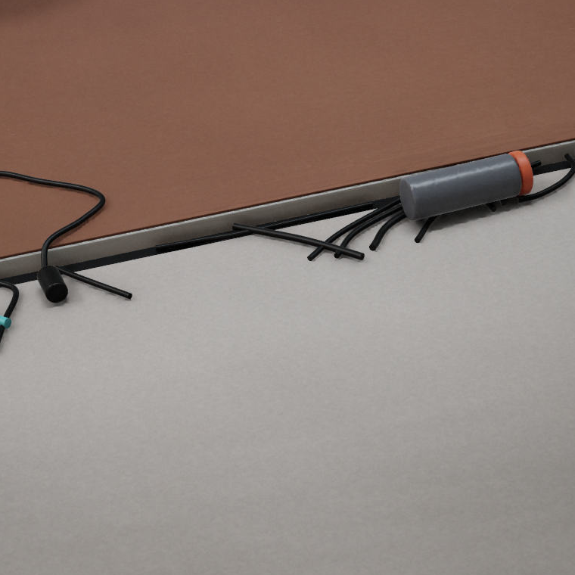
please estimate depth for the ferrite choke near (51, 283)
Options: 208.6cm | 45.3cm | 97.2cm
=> 97.2cm
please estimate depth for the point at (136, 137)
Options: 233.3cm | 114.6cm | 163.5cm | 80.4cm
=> 114.6cm
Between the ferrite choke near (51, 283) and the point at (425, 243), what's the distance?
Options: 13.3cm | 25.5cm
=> 25.5cm
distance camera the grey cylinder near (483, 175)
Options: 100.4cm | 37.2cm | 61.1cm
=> 100.4cm
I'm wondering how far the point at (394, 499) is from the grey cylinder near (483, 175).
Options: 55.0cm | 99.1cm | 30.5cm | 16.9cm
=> 30.5cm
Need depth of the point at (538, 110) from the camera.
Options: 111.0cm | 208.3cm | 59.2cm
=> 111.0cm
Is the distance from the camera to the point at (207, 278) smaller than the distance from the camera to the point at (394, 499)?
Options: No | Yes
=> No
